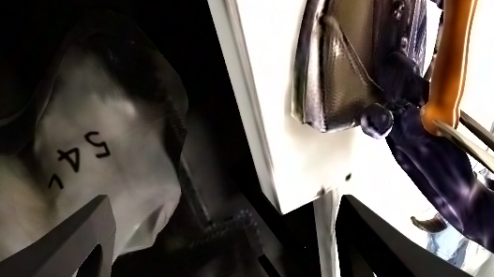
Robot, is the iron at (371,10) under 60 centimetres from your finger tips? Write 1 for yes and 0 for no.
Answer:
1
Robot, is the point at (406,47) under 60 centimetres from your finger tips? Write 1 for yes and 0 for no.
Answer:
1
